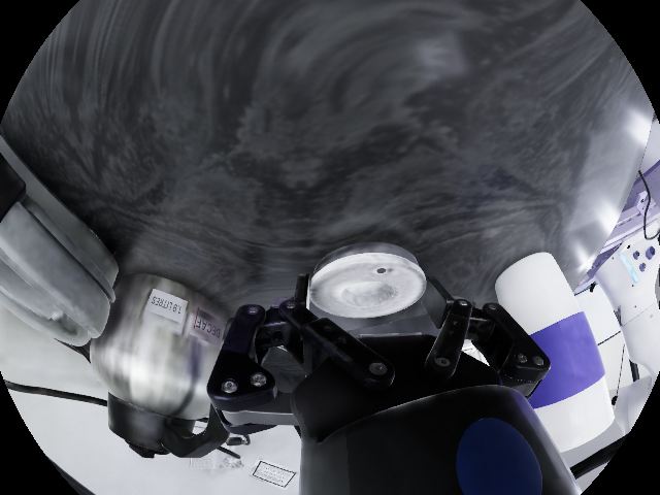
[INFO] the spot at pixel 143,131 vs the white round lid @ 372,290 nearer: The spot at pixel 143,131.
[INFO] the spot at pixel 344,119-the spot at pixel 233,292 closer to camera: The spot at pixel 344,119.
[INFO] depth reading for the spot at pixel 219,316: 8.6 inches.
[INFO] range the spot at pixel 233,292 to the spot at pixel 279,188: 5.1 inches.
[INFO] distant one of the spot at pixel 218,41, the spot at pixel 279,188: The spot at pixel 279,188.
[INFO] range to the spot at pixel 407,34: 2.4 inches.
[INFO] distance from the spot at pixel 407,34 to the white round lid @ 372,290: 6.3 inches.
